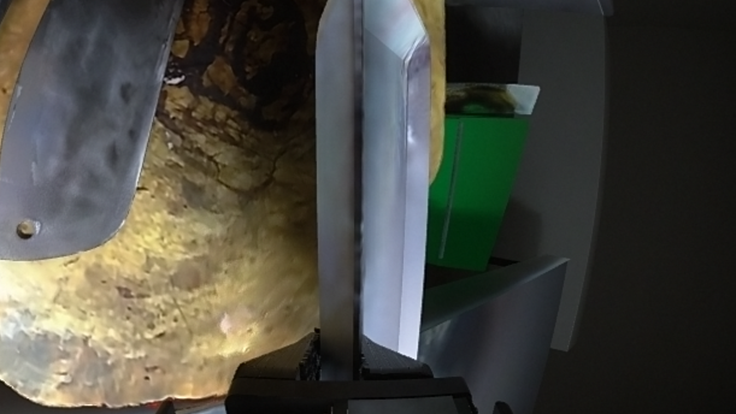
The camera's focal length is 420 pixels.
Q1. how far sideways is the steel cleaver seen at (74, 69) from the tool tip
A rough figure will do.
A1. left by 0.16 metres

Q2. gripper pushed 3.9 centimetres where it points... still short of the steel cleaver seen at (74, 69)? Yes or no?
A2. yes

